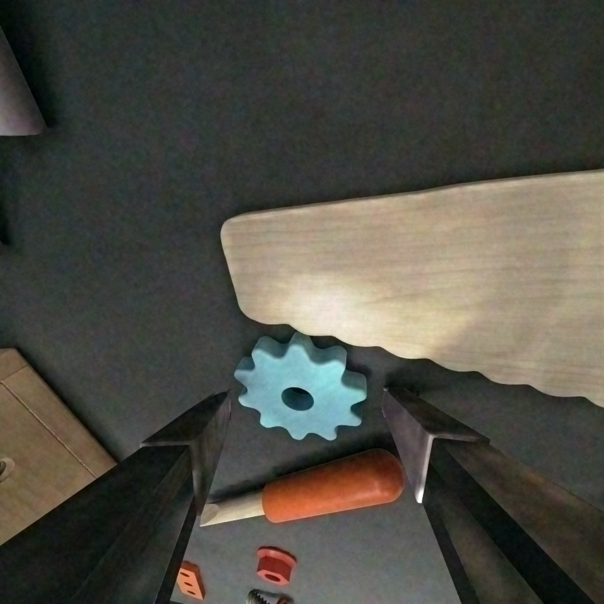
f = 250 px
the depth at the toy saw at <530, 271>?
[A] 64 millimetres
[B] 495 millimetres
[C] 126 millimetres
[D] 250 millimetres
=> A
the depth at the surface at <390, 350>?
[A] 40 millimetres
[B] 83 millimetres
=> B
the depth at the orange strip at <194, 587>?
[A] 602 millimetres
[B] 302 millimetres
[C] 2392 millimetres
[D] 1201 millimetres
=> B
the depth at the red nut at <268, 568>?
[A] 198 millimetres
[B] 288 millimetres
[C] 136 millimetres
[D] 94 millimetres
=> A
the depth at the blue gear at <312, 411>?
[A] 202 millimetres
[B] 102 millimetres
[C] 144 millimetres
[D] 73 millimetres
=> B
